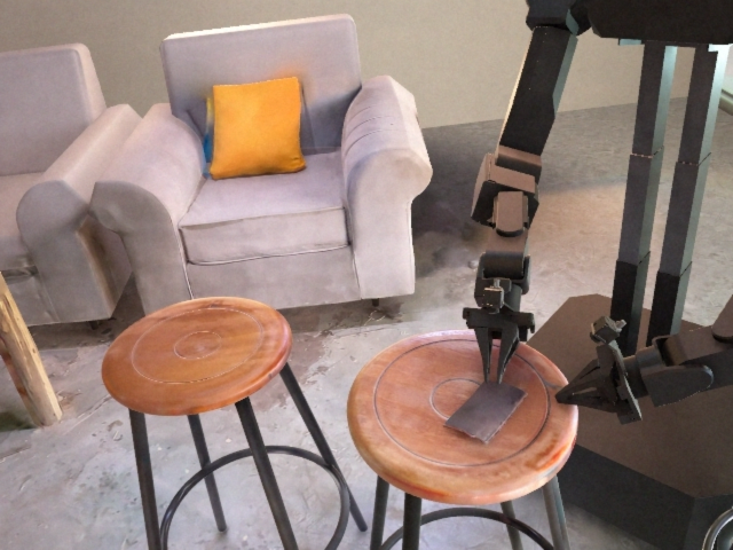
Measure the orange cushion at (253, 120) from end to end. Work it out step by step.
Real size ≈ 35.4 cm
Endpoints: (249, 83), (259, 174)
Size in the image = sqrt((259 - 249)^2 + (174 - 83)^2) = 92 px
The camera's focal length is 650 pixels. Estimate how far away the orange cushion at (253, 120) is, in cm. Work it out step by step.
Distance from the camera = focal length * real size / size in the image = 650 * 35.4 / 92 = 250.1 cm
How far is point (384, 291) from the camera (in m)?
2.314
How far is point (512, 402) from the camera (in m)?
0.933
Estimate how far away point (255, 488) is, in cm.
182.6
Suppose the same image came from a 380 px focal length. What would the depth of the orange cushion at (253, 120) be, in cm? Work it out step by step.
Distance from the camera = focal length * real size / size in the image = 380 * 35.4 / 92 = 146.2 cm
